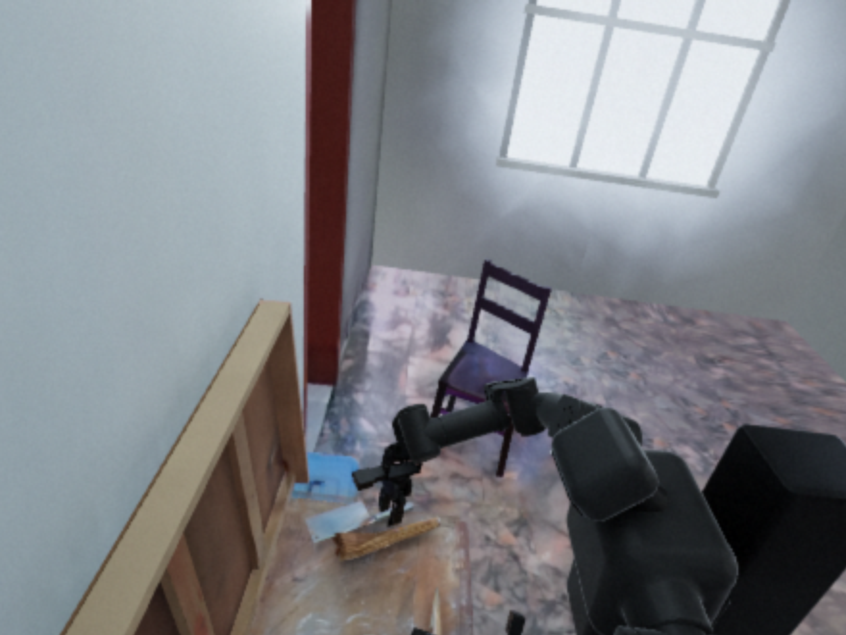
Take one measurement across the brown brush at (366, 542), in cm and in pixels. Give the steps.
True span ≈ 23.9 cm
Opposite edges: (336, 547), (422, 534)
Span in pixels = √((422 - 336)² + (547 - 534)²) = 87 px
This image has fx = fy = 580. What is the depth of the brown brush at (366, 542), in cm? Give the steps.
Depth = focal length × true span / span in pixels = 580 × 23.9 / 87 = 159.3 cm
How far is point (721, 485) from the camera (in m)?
0.878
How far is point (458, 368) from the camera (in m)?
2.678
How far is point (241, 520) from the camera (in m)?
1.245
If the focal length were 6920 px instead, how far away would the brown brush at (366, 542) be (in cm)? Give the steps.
Depth = focal length × true span / span in pixels = 6920 × 23.9 / 87 = 1901.0 cm
